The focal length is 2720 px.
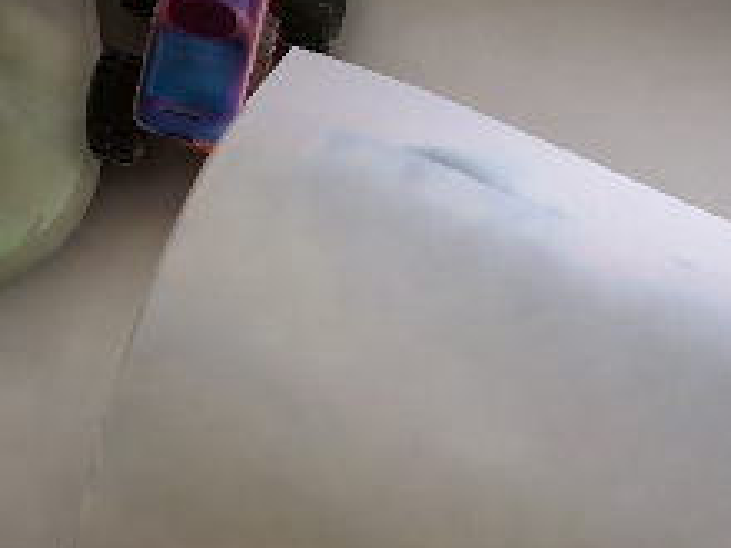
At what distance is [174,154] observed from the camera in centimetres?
65.7

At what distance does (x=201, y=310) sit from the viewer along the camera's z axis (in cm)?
51.5

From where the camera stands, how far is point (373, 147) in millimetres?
527

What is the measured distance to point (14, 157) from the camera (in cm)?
63.9

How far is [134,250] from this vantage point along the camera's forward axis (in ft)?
2.124

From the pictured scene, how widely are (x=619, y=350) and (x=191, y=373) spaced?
81 mm

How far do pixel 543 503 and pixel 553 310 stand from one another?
36 mm

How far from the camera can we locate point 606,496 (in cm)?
50.5

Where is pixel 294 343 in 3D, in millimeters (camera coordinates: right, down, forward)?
(-13, 13, 511)

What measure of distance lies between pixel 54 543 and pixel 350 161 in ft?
0.471

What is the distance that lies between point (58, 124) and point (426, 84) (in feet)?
0.296

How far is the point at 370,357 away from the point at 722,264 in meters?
0.071

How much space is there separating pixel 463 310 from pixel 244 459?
50mm

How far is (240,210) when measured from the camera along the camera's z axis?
1.699ft

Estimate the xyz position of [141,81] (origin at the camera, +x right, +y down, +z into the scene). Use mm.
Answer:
(-51, -44, 617)

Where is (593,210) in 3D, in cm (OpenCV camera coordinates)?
(4.4, -1.2, 52.9)

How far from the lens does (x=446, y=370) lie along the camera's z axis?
0.509 m

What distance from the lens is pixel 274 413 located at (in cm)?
51.3
